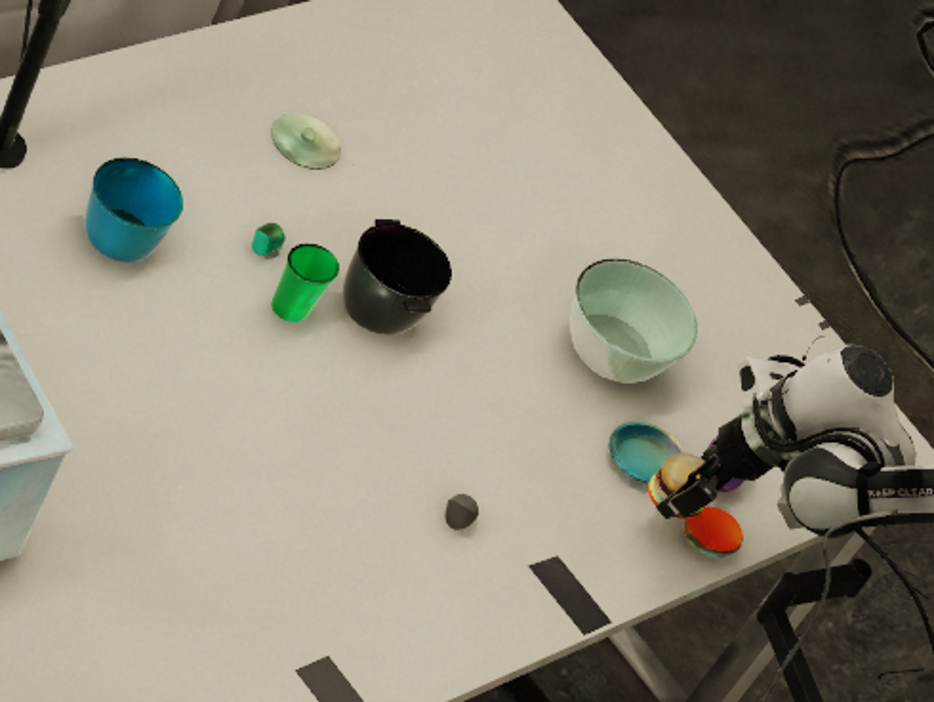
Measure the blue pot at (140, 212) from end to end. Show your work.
Real span ≈ 12.2 cm
Edge pixels: (106, 256), (152, 164)
Span in the image = √((152 − 106)² + (256 − 164)²) = 103 px
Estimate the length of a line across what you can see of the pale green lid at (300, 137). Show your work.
Real span ≈ 9.1 cm
Edge pixels: (272, 124), (339, 157)
Span in the image = √((339 − 272)² + (157 − 124)²) = 75 px
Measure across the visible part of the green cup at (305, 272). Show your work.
Real span ≈ 9.7 cm
Edge pixels: (278, 315), (323, 247)
Span in the image = √((323 − 278)² + (315 − 247)²) = 82 px
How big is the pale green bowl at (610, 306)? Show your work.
Real span ≈ 16.4 cm
Edge pixels: (569, 321), (697, 321)
Span in the image = 697 − 569 = 128 px
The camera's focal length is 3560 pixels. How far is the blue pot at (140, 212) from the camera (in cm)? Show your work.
Distance from the camera = focal length × real span ÷ span in the image = 3560 × 12.2 ÷ 103 = 421.7 cm
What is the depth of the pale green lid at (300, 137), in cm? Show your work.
Distance from the camera = focal length × real span ÷ span in the image = 3560 × 9.1 ÷ 75 = 431.9 cm
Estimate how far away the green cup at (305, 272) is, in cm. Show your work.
Distance from the camera = focal length × real span ÷ span in the image = 3560 × 9.7 ÷ 82 = 421.1 cm
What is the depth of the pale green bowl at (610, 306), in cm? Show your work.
Distance from the camera = focal length × real span ÷ span in the image = 3560 × 16.4 ÷ 128 = 456.1 cm
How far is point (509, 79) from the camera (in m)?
4.644
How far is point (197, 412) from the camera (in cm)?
406.0
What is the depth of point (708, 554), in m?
4.255
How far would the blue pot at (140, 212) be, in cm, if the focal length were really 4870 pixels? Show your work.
Distance from the camera = focal length × real span ÷ span in the image = 4870 × 12.2 ÷ 103 = 576.8 cm
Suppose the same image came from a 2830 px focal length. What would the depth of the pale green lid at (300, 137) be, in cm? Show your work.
Distance from the camera = focal length × real span ÷ span in the image = 2830 × 9.1 ÷ 75 = 343.4 cm
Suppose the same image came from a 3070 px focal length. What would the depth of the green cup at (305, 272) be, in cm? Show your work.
Distance from the camera = focal length × real span ÷ span in the image = 3070 × 9.7 ÷ 82 = 363.2 cm
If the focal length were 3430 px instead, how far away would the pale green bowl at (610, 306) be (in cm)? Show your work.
Distance from the camera = focal length × real span ÷ span in the image = 3430 × 16.4 ÷ 128 = 439.5 cm
